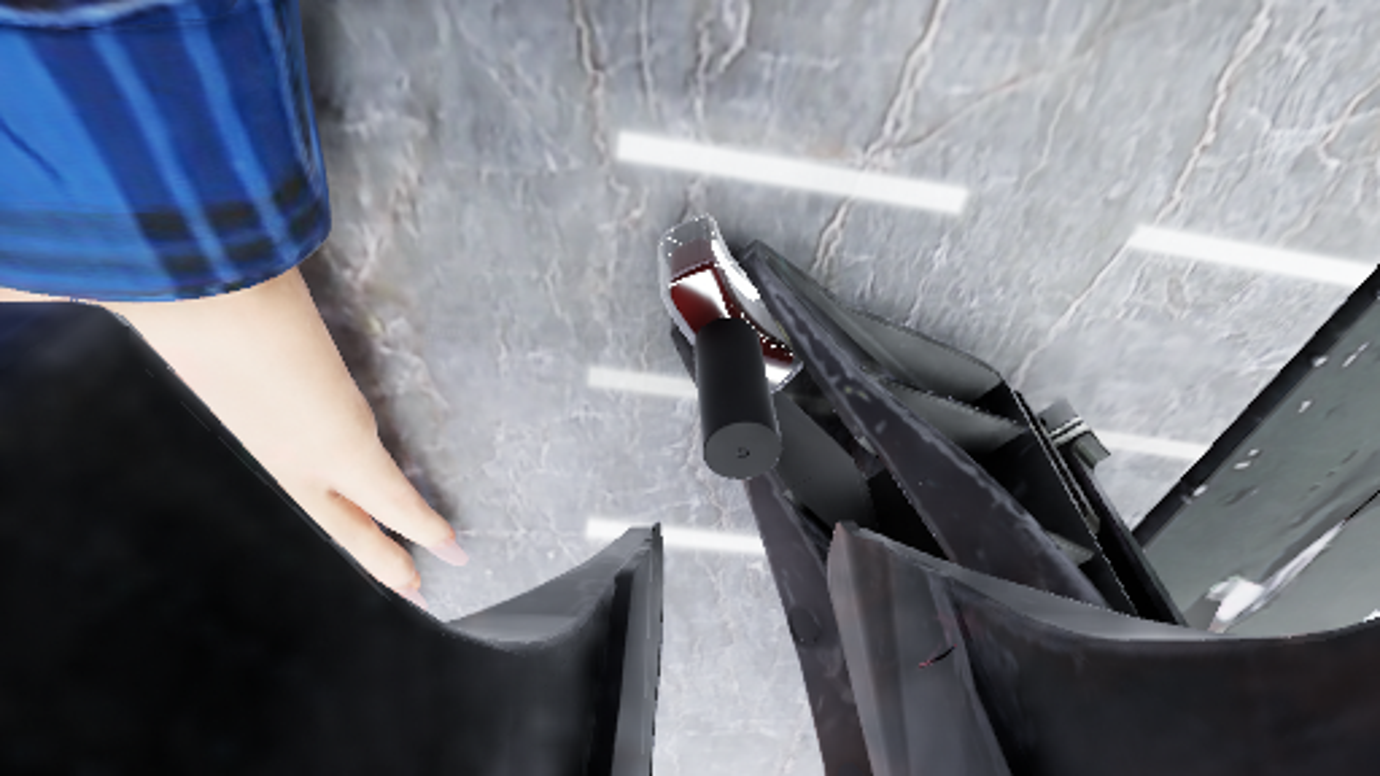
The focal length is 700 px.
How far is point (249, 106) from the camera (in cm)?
11.1
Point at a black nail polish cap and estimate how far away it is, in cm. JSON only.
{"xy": [731, 443], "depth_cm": 13.1}
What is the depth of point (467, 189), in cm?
16.5
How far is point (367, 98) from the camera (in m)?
0.151
